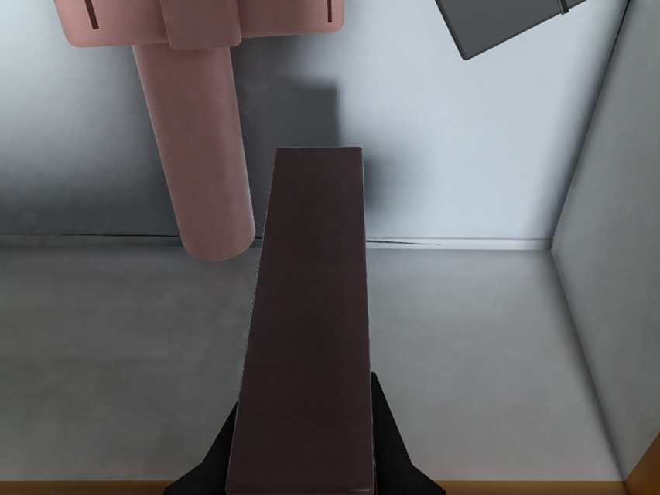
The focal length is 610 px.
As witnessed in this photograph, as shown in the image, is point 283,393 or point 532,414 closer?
point 283,393

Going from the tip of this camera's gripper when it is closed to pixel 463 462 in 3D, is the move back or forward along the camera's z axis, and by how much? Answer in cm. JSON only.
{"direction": "forward", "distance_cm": 4.6}

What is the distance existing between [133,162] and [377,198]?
9.0 centimetres

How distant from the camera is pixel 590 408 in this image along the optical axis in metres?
0.192

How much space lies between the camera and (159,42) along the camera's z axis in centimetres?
15.8

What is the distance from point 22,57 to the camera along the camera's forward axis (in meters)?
0.195

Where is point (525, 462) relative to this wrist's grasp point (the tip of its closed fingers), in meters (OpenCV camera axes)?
(0.061, 0.036, 0.046)

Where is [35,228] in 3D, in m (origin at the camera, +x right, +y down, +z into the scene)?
(-0.117, -0.008, 0.244)

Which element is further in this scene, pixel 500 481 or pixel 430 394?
pixel 430 394

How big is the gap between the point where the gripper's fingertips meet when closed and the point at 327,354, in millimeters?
28

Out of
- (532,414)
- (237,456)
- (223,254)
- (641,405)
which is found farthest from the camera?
(223,254)

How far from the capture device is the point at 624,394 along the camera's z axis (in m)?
0.177

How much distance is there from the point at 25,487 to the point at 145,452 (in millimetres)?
33

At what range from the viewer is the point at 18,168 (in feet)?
0.736

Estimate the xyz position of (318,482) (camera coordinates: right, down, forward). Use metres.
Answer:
(-0.002, 0.035, 0.089)

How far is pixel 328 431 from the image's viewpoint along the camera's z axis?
0.095 m

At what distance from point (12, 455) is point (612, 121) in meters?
0.208

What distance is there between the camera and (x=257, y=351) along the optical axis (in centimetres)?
10.7

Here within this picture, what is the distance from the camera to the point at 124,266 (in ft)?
0.783

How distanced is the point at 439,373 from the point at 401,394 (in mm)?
15

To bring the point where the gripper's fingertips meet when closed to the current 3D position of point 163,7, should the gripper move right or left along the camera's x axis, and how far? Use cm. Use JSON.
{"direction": "left", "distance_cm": 3.7}

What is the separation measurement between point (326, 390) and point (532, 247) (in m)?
0.168

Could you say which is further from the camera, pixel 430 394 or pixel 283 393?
pixel 430 394

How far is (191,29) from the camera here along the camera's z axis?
0.149 metres

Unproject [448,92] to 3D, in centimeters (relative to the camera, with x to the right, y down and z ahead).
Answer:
(3.9, -5.1, 20.0)

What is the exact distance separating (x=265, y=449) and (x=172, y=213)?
0.159 metres

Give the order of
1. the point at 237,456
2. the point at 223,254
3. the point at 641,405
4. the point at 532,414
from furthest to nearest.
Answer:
1. the point at 223,254
2. the point at 532,414
3. the point at 641,405
4. the point at 237,456
